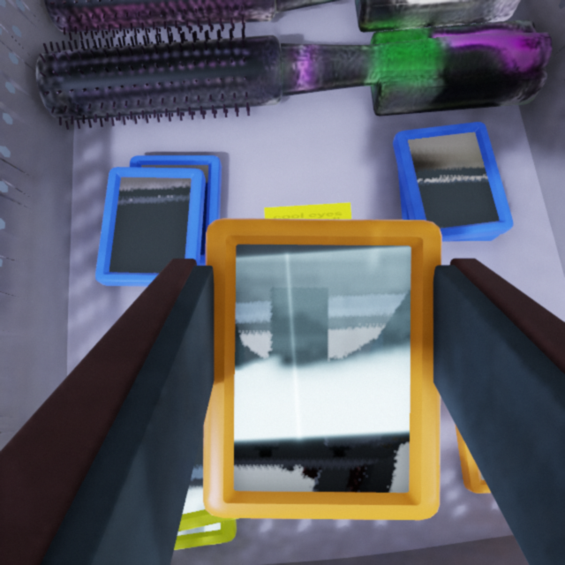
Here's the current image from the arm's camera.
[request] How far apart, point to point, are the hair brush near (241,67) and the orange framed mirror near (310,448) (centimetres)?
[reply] 17.1 centimeters
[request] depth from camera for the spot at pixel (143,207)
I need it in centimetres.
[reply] 19.2 centimeters
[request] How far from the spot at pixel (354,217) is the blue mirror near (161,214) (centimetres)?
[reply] 8.6 centimeters
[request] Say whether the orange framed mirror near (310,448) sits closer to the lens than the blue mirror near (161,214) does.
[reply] yes
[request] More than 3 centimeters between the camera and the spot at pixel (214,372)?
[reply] yes
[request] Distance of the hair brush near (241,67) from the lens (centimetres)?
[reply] 19.5 centimeters
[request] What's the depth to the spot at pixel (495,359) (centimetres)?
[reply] 5.5 centimeters
